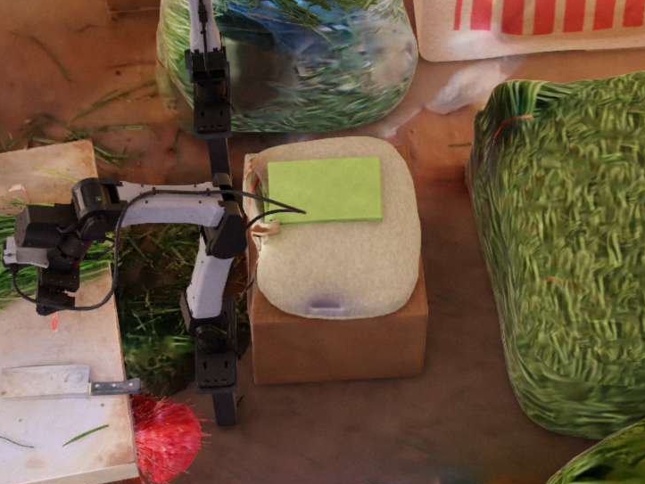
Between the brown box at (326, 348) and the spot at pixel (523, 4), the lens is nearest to the brown box at (326, 348).
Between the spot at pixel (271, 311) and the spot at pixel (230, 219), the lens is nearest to the spot at pixel (230, 219).
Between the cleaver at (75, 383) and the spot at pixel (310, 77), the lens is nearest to the cleaver at (75, 383).
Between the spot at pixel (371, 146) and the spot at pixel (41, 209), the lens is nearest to the spot at pixel (41, 209).
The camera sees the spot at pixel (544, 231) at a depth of 2.8 metres.
